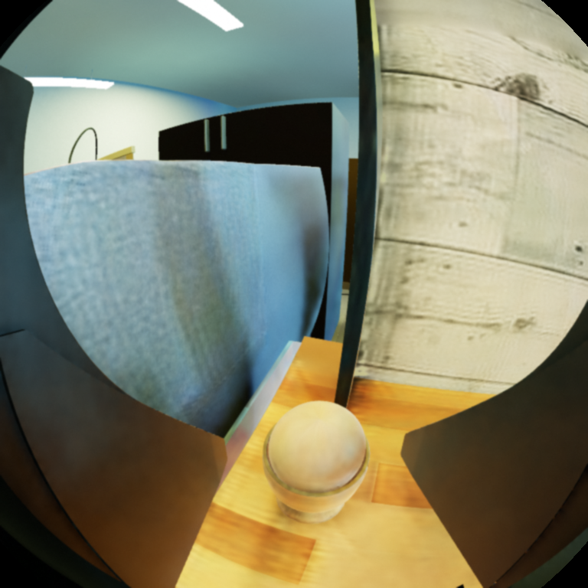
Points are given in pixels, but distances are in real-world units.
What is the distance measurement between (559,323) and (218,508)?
0.272 meters

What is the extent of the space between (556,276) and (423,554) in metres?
0.198

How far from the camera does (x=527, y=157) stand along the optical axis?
0.103 m

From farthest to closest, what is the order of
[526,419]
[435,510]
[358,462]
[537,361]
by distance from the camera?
[537,361] → [358,462] → [435,510] → [526,419]

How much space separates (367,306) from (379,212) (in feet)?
0.221

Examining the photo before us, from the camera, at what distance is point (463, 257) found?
148 millimetres

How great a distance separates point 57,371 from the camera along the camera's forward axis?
0.075ft

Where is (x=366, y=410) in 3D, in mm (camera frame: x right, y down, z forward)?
(55, 88, 182)

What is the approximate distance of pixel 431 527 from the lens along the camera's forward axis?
94mm

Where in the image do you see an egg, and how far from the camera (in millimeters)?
(321, 439), 84 millimeters

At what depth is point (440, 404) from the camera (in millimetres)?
179

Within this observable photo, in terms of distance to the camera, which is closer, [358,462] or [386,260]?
[358,462]

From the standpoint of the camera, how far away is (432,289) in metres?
0.164

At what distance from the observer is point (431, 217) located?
0.476ft

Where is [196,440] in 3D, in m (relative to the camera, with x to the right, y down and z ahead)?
(-0.027, 0.041, 0.063)

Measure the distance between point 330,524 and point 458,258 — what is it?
0.586ft

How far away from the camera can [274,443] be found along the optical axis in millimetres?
91

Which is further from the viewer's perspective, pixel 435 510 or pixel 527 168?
pixel 527 168
